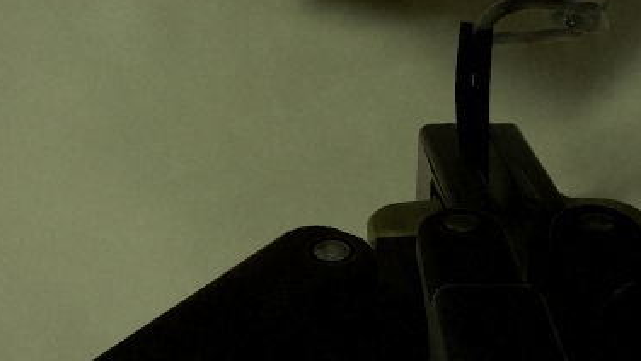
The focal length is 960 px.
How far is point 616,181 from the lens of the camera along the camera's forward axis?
0.899ft

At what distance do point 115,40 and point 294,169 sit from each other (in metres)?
0.055

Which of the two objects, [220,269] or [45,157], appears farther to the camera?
[220,269]

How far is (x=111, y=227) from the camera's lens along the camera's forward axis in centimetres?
21.0

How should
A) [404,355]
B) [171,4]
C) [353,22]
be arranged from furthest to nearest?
[353,22], [171,4], [404,355]

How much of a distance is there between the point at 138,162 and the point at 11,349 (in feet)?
0.168

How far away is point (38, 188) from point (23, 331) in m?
0.035

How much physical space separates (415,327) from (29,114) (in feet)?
0.331

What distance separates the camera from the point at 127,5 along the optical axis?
190mm

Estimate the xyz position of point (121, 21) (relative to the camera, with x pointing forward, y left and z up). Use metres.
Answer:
(0.191, 0.040, 0.032)

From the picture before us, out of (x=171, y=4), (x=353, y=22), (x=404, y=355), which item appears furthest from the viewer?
(x=353, y=22)

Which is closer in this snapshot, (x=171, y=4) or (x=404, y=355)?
(x=404, y=355)

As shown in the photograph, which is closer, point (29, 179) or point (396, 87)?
point (29, 179)

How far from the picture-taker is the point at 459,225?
0.129m

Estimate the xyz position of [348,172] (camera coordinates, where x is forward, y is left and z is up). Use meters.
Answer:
(0.232, -0.007, 0.002)

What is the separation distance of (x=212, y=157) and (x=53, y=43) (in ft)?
0.147

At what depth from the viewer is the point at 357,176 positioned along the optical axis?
0.234 metres

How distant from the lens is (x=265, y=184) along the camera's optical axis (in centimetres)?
22.3

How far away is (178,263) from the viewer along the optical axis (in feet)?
0.728

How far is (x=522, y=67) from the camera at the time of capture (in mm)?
241

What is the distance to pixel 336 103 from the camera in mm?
222

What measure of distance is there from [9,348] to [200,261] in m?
0.046

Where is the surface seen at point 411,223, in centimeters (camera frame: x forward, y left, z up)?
(14.2, -1.3, -0.6)
